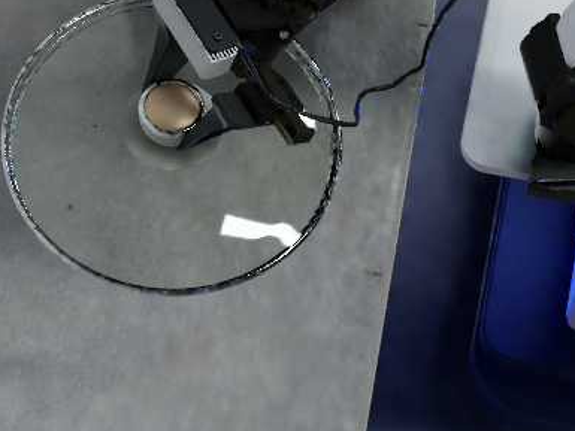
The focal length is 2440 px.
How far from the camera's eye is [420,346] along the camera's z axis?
2.642 m

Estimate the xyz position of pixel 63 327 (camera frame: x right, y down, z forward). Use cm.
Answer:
(-16.8, 8.4, 182.3)

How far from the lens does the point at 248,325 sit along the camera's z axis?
1.831 metres

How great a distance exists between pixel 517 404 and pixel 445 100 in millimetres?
427

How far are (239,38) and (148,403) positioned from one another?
0.353m

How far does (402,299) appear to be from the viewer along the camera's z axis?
8.739 feet

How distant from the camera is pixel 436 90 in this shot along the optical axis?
277.0cm

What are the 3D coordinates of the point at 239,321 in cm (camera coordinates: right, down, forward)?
(-3.6, 7.9, 183.2)

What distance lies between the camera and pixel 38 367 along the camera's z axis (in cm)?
180.8

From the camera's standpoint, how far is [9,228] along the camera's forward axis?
6.080 feet

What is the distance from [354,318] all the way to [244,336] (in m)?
0.084

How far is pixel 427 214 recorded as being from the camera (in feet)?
8.880

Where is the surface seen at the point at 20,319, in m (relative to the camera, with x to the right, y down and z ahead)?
(-0.200, 0.079, 1.823)

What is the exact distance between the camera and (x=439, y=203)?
2.713m

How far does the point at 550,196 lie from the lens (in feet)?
6.181
